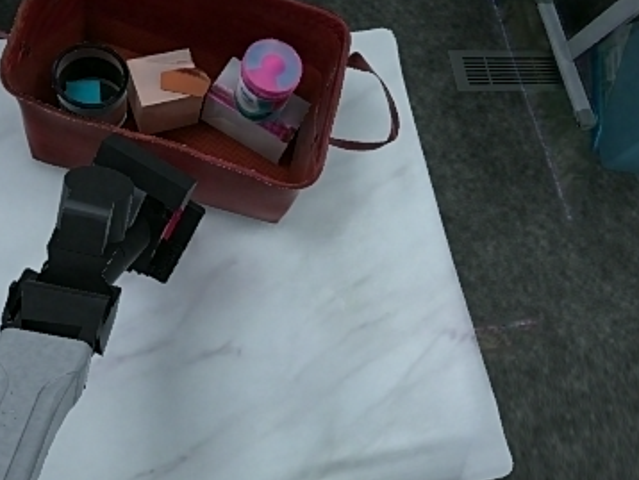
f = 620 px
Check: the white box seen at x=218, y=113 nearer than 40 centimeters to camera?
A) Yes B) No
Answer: B
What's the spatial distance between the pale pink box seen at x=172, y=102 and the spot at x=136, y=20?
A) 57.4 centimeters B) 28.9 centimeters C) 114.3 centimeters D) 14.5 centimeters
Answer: D
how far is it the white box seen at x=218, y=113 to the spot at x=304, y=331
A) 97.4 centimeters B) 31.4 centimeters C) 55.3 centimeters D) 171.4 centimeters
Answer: B
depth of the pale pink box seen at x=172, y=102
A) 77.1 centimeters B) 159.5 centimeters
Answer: A
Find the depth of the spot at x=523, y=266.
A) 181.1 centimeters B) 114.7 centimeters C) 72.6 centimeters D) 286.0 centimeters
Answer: A
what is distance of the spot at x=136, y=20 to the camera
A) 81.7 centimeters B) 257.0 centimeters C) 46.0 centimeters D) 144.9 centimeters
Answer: A
